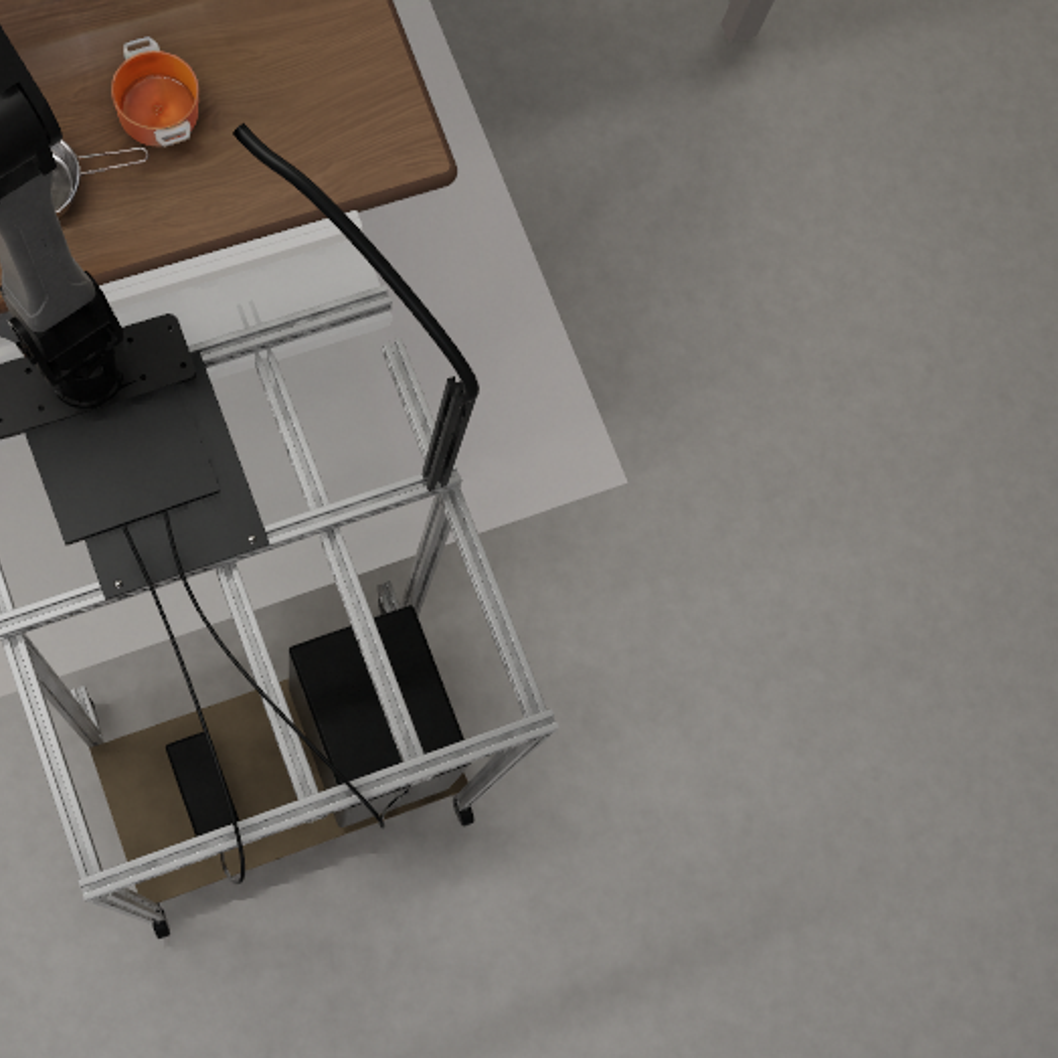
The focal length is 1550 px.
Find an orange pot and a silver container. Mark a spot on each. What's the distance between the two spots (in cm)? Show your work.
Orange pot: at (160, 77), depth ~ 156.4 cm
Silver container: at (61, 193), depth ~ 153.3 cm
Offset in the image plane ~ 15.7 cm
Depth offset = 156.4 - 153.3 = 3.1 cm
Total distance = sqrt(offset in the image plane**2 + depth offset**2) = sqrt(15.7**2 + 3.1**2) = 16.0 cm
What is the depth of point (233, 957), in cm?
209.7
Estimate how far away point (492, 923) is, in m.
2.13
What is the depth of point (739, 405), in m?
2.32
